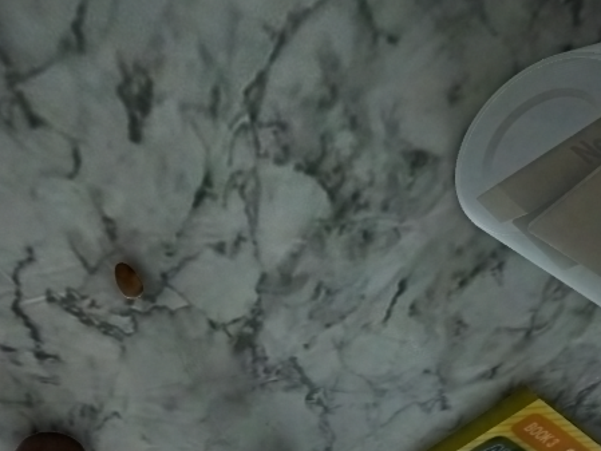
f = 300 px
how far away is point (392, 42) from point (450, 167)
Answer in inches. 2.5 inches
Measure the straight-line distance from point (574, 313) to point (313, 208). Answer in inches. 7.0 inches
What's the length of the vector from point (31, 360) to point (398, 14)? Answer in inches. 10.4 inches
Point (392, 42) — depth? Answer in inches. 5.3 inches
